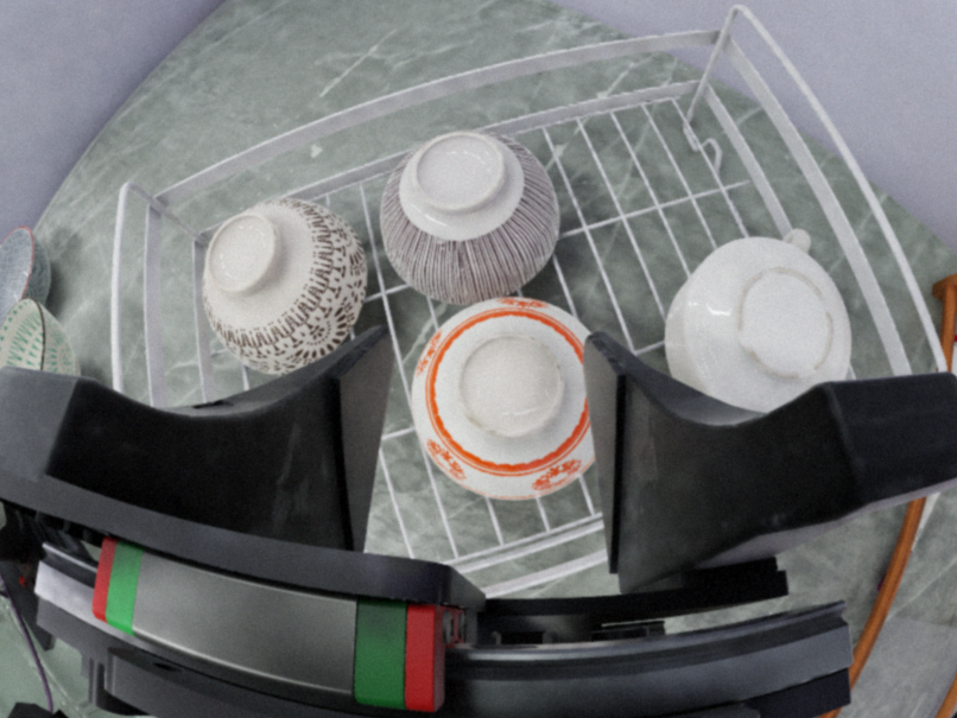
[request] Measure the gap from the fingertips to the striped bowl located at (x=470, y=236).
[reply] 11.0 cm
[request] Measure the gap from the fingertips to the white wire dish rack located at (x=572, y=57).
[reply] 20.4 cm
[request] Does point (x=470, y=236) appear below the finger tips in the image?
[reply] no
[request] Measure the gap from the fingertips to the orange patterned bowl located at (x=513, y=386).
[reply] 7.2 cm
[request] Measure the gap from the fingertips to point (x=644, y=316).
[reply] 20.7 cm
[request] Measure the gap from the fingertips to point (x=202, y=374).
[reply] 23.0 cm
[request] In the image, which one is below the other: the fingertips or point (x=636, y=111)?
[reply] the fingertips
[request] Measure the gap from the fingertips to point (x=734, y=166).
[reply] 31.5 cm
